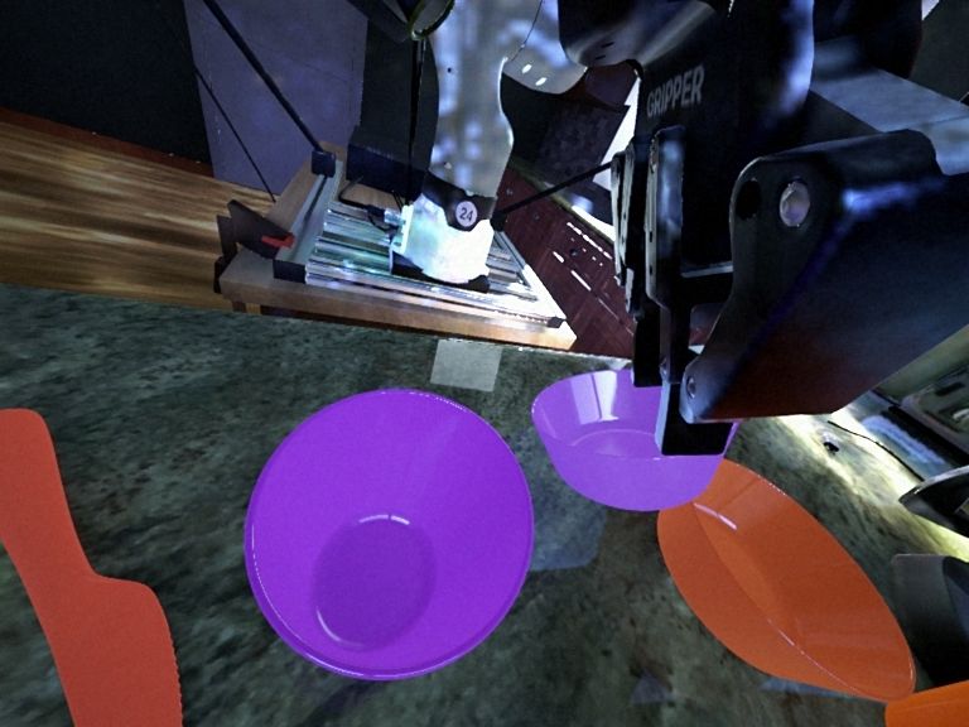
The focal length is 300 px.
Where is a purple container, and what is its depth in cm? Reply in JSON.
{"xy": [398, 496], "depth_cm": 14.9}
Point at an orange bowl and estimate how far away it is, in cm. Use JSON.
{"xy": [767, 548], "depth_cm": 21.8}
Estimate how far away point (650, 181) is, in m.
0.08
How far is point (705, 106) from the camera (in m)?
0.06
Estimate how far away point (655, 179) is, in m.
0.07
